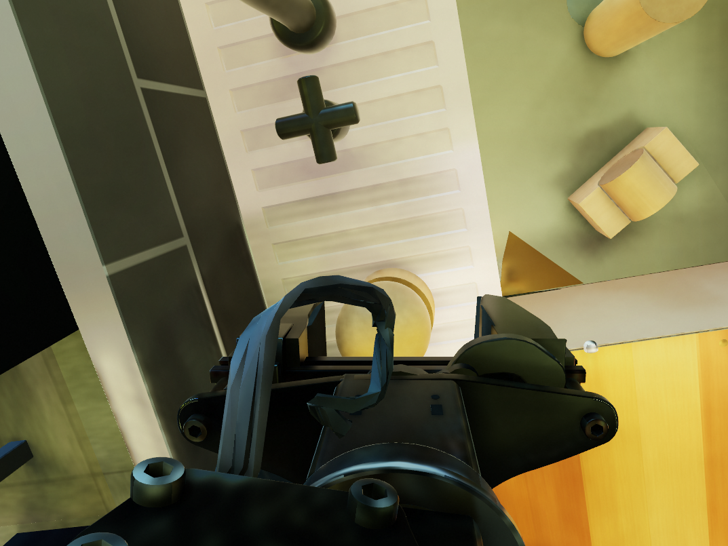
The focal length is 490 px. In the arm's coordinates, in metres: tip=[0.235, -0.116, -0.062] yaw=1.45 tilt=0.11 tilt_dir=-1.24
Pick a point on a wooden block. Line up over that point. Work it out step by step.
Wooden block: at (663, 140)
Spot straight below the gripper: (407, 308)
Offset right in the picture ≈ 0.129 m
Offset up in the picture ≈ 0.066 m
Picture right, in the arm's axes = (cos(yaw), sin(yaw)) = (cos(1.45), sin(1.45)) = (0.121, 0.993)
Picture up, in the arm's axes = (-sin(yaw), cos(yaw)) = (-0.993, 0.121)
Move = offset right · picture right + offset up · picture up = 0.129 · (0.121, 0.993) + 0.066 · (-0.993, 0.121) = (-0.050, 0.136) m
New position = tip + move = (0.235, -0.116) + (-0.050, 0.136) = (0.185, 0.020) m
Distance to move = √((-0.050)² + 0.136²) = 0.145 m
Lined up before moving (within 0.02 m)? 0.145 ≥ 0.02, so no
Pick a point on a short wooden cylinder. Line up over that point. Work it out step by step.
Short wooden cylinder: at (636, 171)
Spot straight below the gripper: (407, 308)
Offset right in the picture ≈ 0.113 m
Offset up in the picture ≈ 0.050 m
Picture right, in the arm's axes = (cos(yaw), sin(yaw)) = (cos(1.45), sin(1.45)) = (0.121, 0.993)
Picture up, in the arm's axes = (-sin(yaw), cos(yaw)) = (-0.993, 0.121)
Move = offset right · picture right + offset up · picture up = 0.113 · (0.121, 0.993) + 0.050 · (-0.993, 0.121) = (-0.036, 0.118) m
New position = tip + move = (0.235, -0.116) + (-0.036, 0.118) = (0.199, 0.002) m
Distance to move = √((-0.036)² + 0.118²) = 0.123 m
Lined up before moving (within 0.02 m)? 0.123 ≥ 0.02, so no
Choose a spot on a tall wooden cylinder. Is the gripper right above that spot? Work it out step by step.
Tall wooden cylinder: at (634, 8)
Spot straight below the gripper: (407, 308)
Offset right in the picture ≈ 0.090 m
Offset up in the picture ≈ 0.120 m
Picture right, in the arm's axes = (cos(yaw), sin(yaw)) = (cos(1.45), sin(1.45)) = (0.121, 0.993)
Picture up, in the arm's axes = (-sin(yaw), cos(yaw)) = (-0.993, 0.121)
Move = offset right · picture right + offset up · picture up = 0.090 · (0.121, 0.993) + 0.120 · (-0.993, 0.121) = (-0.108, 0.104) m
New position = tip + move = (0.235, -0.116) + (-0.108, 0.104) = (0.127, -0.012) m
Distance to move = √((-0.108)² + 0.104²) = 0.150 m
Lined up (within 0.02 m)? 0.150 ≥ 0.02, so no
